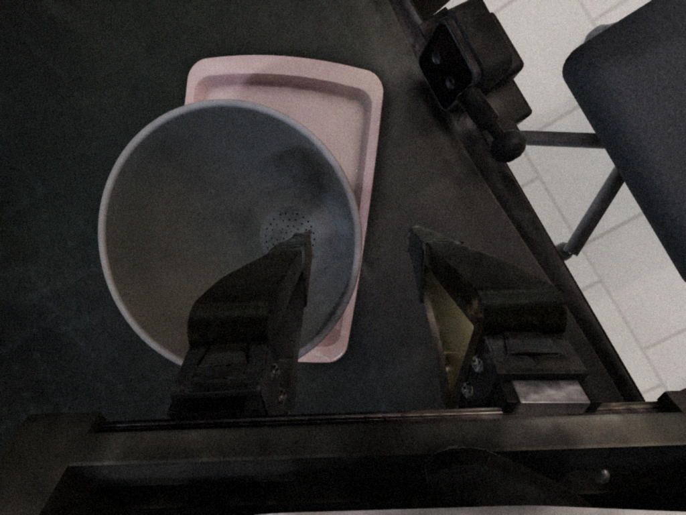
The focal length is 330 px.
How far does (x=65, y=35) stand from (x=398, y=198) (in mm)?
302

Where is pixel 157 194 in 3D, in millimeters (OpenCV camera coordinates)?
(-101, -34, 178)

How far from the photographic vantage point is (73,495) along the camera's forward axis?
62 mm

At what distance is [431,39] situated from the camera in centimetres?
20.0

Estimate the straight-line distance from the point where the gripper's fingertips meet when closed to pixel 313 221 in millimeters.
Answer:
97

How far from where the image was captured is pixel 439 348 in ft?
0.379

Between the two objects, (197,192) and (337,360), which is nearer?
(197,192)

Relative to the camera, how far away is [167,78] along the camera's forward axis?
0.849 ft

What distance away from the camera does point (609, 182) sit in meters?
0.813

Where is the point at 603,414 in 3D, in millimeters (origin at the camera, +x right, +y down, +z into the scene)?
(54, 33, 68)

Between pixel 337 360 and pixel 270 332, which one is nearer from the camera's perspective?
pixel 270 332

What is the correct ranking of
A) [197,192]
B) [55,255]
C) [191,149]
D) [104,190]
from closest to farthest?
[104,190] < [191,149] < [197,192] < [55,255]

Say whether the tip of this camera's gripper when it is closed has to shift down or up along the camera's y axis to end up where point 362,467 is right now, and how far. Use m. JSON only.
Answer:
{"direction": "down", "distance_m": 0.051}

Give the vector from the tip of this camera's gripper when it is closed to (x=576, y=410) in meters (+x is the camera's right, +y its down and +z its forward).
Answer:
(0.041, 0.043, -0.087)

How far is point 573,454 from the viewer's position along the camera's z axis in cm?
6.1

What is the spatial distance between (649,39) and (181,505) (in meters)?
0.756

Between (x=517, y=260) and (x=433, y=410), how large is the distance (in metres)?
0.199

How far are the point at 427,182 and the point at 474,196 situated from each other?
0.035m

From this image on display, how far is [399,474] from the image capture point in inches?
2.58

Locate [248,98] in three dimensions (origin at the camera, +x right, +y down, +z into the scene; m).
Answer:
(-0.072, -0.122, 0.251)

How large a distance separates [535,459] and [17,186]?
0.402m

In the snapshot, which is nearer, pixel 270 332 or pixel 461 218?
pixel 270 332

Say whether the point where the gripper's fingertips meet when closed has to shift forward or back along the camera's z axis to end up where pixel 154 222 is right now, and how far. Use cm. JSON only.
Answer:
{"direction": "forward", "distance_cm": 2.8}

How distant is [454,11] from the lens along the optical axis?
18.2 centimetres

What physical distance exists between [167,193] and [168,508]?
0.509ft

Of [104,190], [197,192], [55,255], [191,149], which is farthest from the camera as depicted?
[55,255]

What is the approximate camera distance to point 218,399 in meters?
0.070
